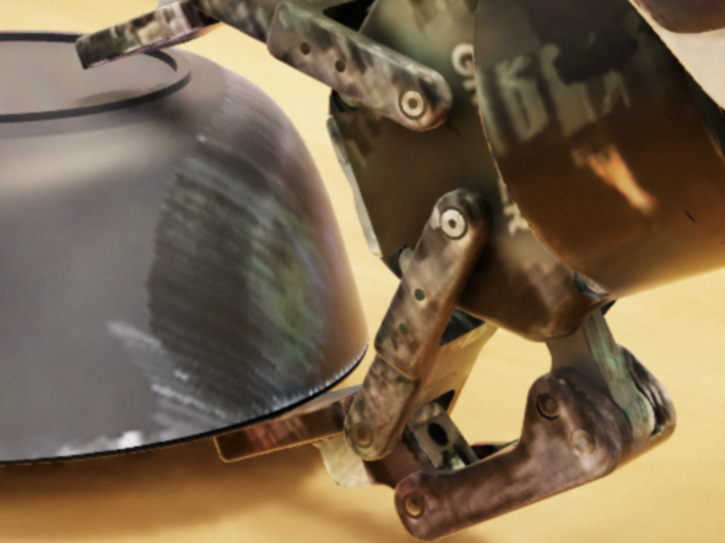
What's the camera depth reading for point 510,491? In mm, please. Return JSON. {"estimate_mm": 627}
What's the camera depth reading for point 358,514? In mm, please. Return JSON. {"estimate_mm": 671}
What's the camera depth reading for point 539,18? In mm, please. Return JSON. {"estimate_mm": 575}
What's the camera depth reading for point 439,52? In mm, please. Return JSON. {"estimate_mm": 613}
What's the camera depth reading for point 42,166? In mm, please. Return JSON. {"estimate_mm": 644}
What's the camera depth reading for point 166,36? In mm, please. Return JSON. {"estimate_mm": 653}
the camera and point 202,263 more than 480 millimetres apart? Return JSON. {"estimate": true}
